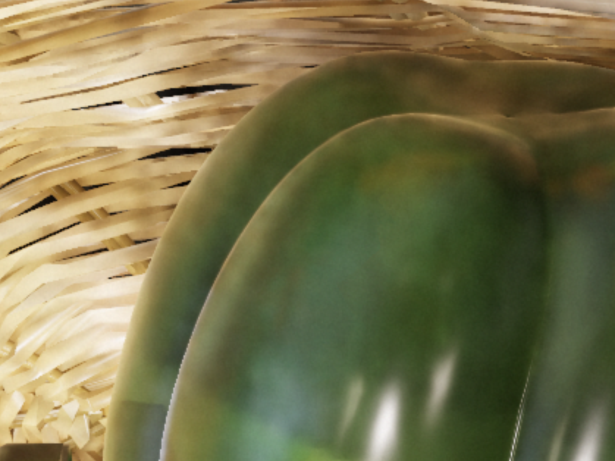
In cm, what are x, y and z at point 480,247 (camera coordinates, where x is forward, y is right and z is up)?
(16.8, 1.6, -0.2)

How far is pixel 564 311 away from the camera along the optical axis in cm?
16.9

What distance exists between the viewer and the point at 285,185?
0.180 metres

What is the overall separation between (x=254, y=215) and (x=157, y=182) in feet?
0.178

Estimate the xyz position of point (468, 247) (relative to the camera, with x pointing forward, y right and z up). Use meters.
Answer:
(0.168, 0.015, -0.002)

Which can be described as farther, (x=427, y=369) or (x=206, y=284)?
(x=206, y=284)

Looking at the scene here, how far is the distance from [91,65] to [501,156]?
0.052 metres

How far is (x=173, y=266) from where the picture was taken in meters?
0.191

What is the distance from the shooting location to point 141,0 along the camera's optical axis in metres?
0.186

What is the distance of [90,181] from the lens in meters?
0.235

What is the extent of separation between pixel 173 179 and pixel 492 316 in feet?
0.259

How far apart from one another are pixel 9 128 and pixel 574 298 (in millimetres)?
80

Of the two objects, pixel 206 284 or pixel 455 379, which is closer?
pixel 455 379

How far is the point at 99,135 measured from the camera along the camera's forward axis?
22.0cm

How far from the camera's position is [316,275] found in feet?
0.557

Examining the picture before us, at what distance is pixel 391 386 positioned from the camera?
0.165m

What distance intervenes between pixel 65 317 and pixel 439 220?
85mm

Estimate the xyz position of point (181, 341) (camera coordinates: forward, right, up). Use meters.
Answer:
(0.188, -0.014, -0.012)

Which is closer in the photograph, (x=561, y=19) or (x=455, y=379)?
(x=455, y=379)

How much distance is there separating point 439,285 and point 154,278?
41 millimetres

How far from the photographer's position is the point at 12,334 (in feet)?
0.788
